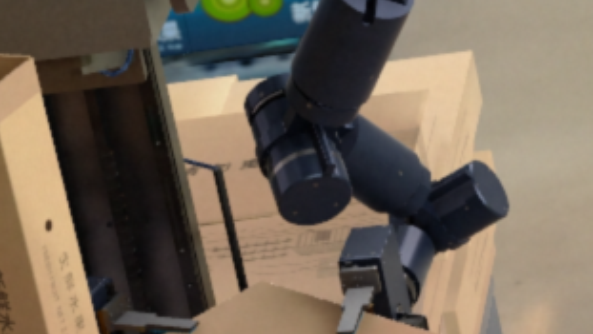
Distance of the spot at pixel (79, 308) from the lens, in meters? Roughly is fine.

The photo places the spot at pixel (79, 308) at a depth of 4.5 m.

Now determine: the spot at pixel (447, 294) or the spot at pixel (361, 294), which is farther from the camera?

Between the spot at pixel (447, 294) and the spot at pixel (361, 294), the more distant from the lens is the spot at pixel (447, 294).

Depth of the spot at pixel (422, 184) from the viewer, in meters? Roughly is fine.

Looking through the camera, the spot at pixel (422, 184) is about 4.9 m away.

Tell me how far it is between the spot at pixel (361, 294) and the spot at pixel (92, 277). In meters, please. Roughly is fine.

The direct distance between the spot at pixel (361, 294) and the spot at pixel (92, 277) works out to 0.3 m.

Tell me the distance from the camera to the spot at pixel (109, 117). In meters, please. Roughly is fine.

Relative to the camera, the spot at pixel (109, 117) sits at a depth of 5.0 m.

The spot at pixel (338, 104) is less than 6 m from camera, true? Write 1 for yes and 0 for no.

1

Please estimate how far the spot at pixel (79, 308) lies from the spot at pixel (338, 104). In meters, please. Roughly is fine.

The real-world distance between the spot at pixel (79, 308) and the spot at pixel (338, 104) is approximately 0.4 m.

